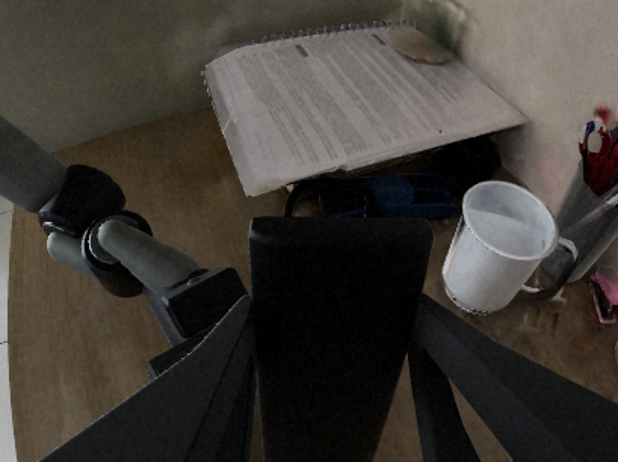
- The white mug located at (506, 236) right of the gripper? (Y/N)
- Y
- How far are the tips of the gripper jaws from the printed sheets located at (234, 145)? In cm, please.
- about 31.9 cm
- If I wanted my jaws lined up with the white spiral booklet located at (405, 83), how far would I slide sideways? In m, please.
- right: 0.115 m
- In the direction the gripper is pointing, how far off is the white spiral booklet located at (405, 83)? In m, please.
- about 0.388 m
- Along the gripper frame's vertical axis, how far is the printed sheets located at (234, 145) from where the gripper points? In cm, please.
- down: 6.3 cm
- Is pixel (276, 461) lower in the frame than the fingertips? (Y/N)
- Y
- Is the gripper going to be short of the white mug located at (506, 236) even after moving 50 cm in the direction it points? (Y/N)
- N
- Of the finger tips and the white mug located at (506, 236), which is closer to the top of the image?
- the white mug located at (506, 236)
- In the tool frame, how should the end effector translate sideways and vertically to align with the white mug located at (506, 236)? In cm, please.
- right: 19.0 cm and down: 12.0 cm
